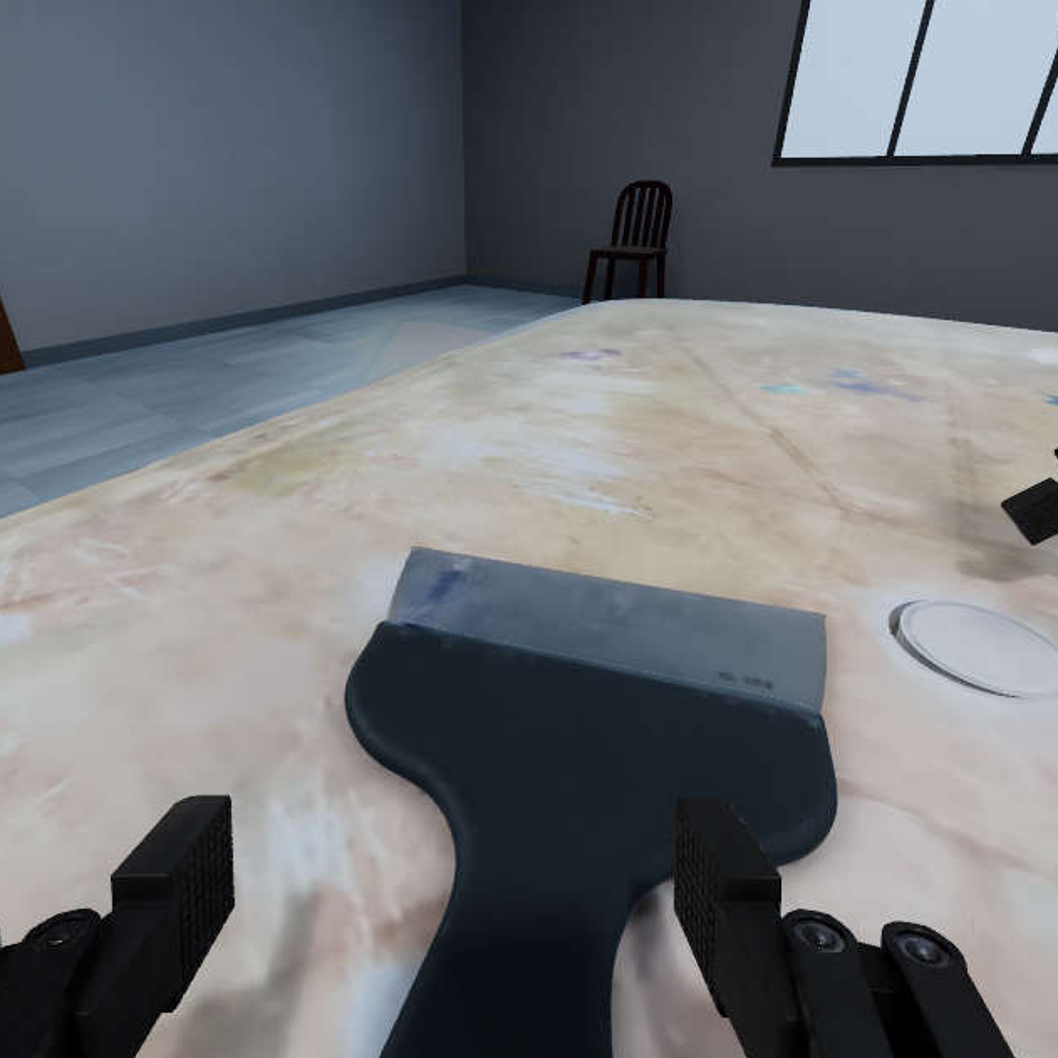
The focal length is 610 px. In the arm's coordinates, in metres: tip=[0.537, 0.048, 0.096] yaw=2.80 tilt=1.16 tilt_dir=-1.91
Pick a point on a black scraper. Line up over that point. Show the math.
Black scraper: at (616, 731)
Going straight down, the gripper lands at: (459, 1007)
Error right in the image: about 0.042 m
Error up in the image: about 0.067 m
Image right, in the arm's axes = (cos(yaw), sin(yaw)) = (cos(2.80), sin(2.80)) = (-0.942, 0.335)
Image up, in the arm's axes = (-sin(yaw), cos(yaw)) = (-0.335, -0.942)
Move = error right * image right + error up * image up = 0.042 * (-0.942, 0.335) + 0.067 * (-0.335, -0.942) = (-0.062, -0.049) m
Target = tip + move = (0.537, 0.048) + (-0.062, -0.049) = (0.475, -0.001) m
Length of the move = sqrt((-0.062)^2 + (-0.049)^2) = 0.079 m
Lined up before moving (within 0.02 m)? 0.079 >= 0.02, so no
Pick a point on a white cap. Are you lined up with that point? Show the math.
White cap: at (939, 641)
Going straight down, the gripper lands at: (459, 1007)
Error right in the image: about 0.168 m
Error up in the image: about 0.115 m
Image right, in the arm's axes = (cos(yaw), sin(yaw)) = (cos(2.80), sin(2.80)) = (-0.942, 0.335)
Image up, in the arm's axes = (-sin(yaw), cos(yaw)) = (-0.335, -0.942)
Move = error right * image right + error up * image up = 0.168 * (-0.942, 0.335) + 0.115 * (-0.335, -0.942) = (-0.197, -0.052) m
Target = tip + move = (0.537, 0.048) + (-0.197, -0.052) = (0.340, -0.004) m
Length of the move = sqrt((-0.197)^2 + (-0.052)^2) = 0.204 m
Lined up (within 0.02 m)? 0.204 >= 0.02, so no
